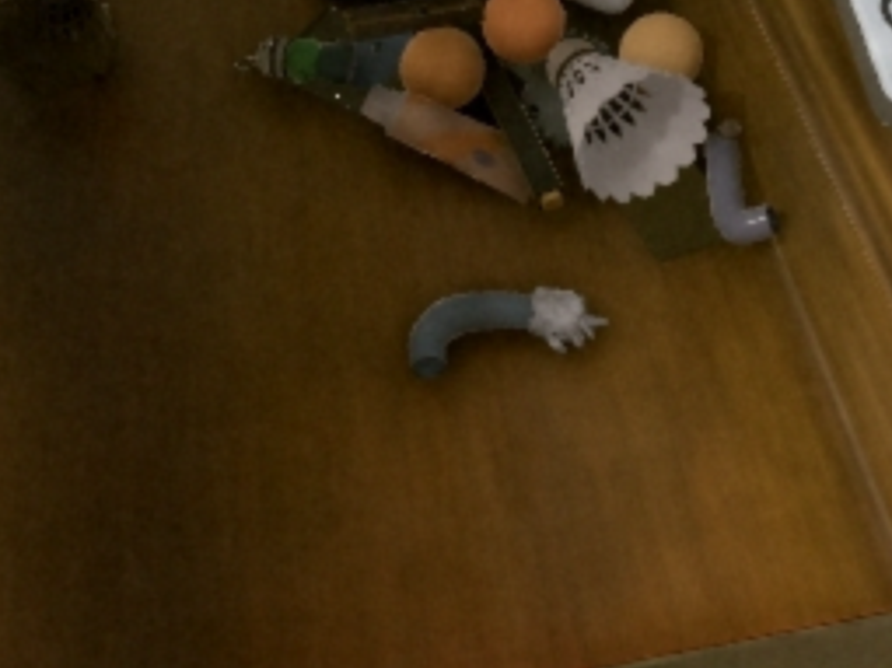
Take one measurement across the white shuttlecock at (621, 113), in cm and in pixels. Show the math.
True span ≈ 5.9 cm
Endpoints: (571, 129), (702, 88)
Apparent span = √((702 - 571)² + (129 - 88)²) = 137 px
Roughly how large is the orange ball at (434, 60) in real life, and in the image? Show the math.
True span ≈ 3.8 cm
Endpoints: (405, 48), (482, 82)
Apparent span = √((482 - 405)² + (82 - 48)²) = 84 px
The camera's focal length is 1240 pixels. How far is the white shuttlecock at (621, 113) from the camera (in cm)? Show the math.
Distance = focal length · true span / apparent span = 1240 · 5.9 / 137 = 53.4 cm
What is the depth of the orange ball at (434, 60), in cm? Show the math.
Distance = focal length · true span / apparent span = 1240 · 3.8 / 84 = 56.1 cm
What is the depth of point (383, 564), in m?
0.432
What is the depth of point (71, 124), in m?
0.556
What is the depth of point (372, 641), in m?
0.415
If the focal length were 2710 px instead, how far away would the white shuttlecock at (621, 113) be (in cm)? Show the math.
Distance = focal length · true span / apparent span = 2710 · 5.9 / 137 = 116.7 cm
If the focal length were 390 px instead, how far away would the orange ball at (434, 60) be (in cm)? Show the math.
Distance = focal length · true span / apparent span = 390 · 3.8 / 84 = 17.6 cm
